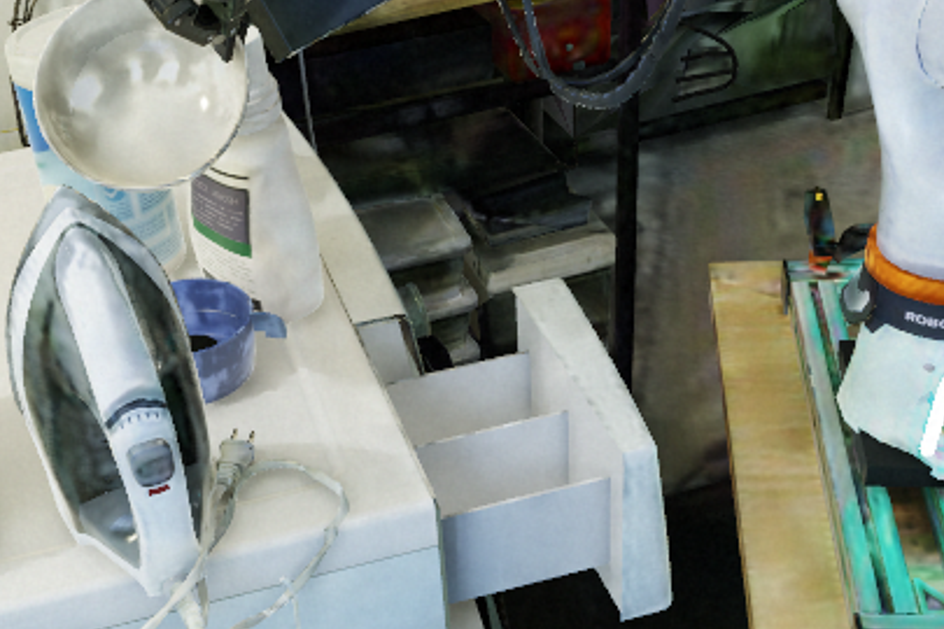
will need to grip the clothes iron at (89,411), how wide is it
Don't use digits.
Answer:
eleven centimetres
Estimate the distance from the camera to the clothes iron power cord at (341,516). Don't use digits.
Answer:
eighty-eight centimetres
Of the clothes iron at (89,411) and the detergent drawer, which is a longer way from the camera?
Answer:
the detergent drawer
